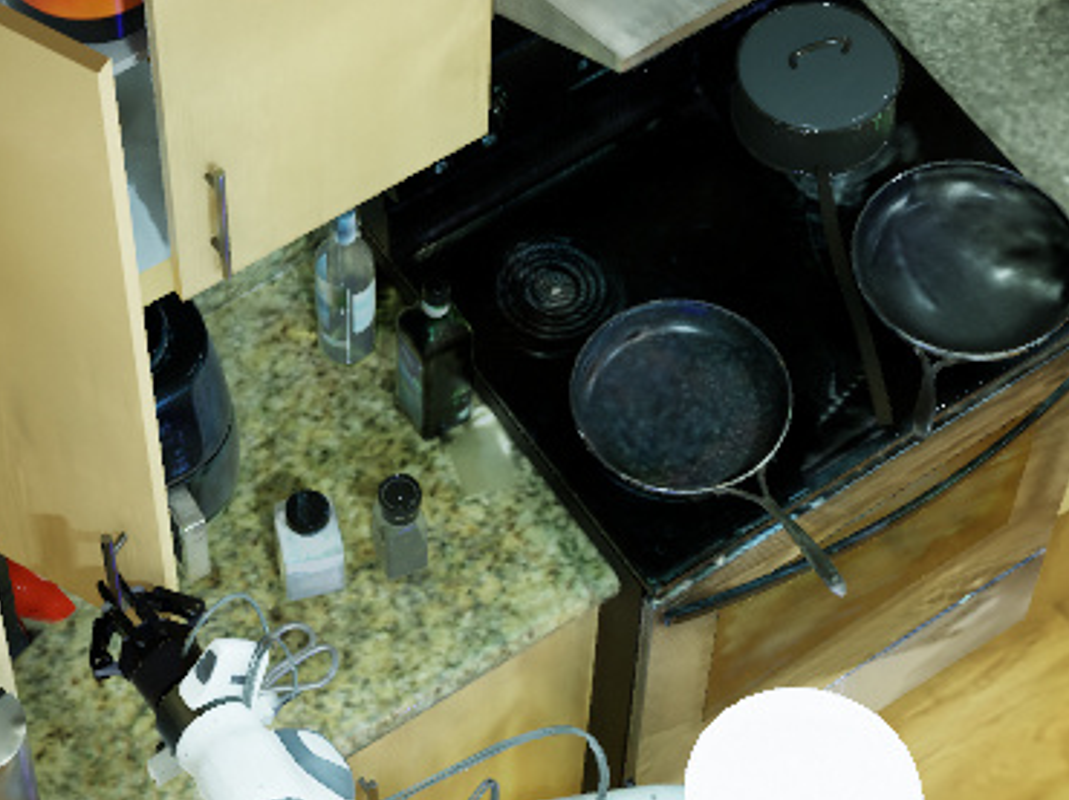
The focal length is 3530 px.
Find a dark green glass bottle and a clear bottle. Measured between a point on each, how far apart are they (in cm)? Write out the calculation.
Dark green glass bottle: pixel (440, 391), depth ≈ 437.2 cm
Clear bottle: pixel (339, 333), depth ≈ 446.2 cm
Gap across the image ≈ 14.2 cm
Depth gap = 446.2 - 437.2 = 9.0 cm
Distance = √(gap across the image² + depth gap²) = √(14.2² + 9.0²) = 16.8 cm
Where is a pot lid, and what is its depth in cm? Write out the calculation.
Position in the image: (839, 79)
Edge pixels: (733, 67), (900, 67)
Apparent size = 900 - 733 = 167 px
Real size ≈ 21.5 cm
Distance from the camera = focal length × real size / apparent size = 3530 × 21.5 / 167 = 454.5 cm
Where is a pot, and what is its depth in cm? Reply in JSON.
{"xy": [781, 154], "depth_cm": 458.6}
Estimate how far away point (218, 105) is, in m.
3.641
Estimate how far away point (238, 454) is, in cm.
436.1
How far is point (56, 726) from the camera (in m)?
4.254
